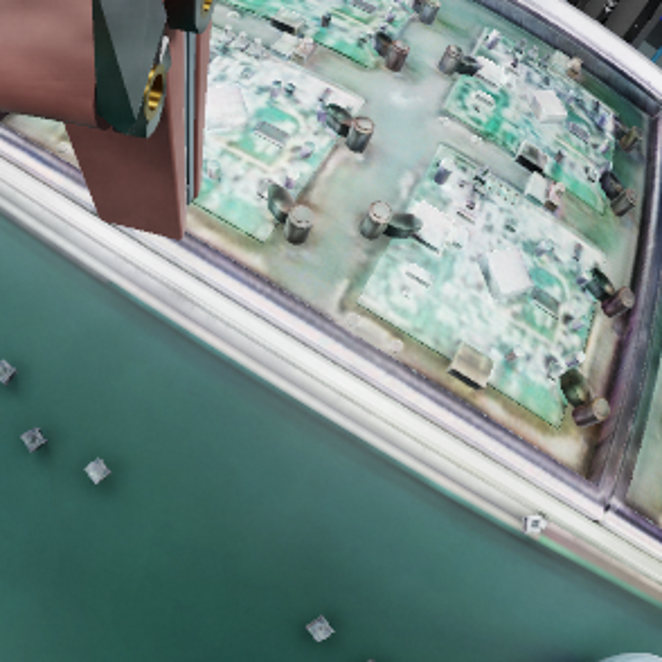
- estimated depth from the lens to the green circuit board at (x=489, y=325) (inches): 8.3
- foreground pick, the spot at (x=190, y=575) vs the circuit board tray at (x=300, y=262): spot at (x=190, y=575)
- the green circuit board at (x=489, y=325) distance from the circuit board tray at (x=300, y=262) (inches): 3.2
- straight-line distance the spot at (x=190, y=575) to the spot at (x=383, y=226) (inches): 5.7
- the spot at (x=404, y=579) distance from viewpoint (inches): 6.6
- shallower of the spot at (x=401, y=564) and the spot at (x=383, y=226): spot at (x=401, y=564)
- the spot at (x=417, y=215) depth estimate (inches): 8.5
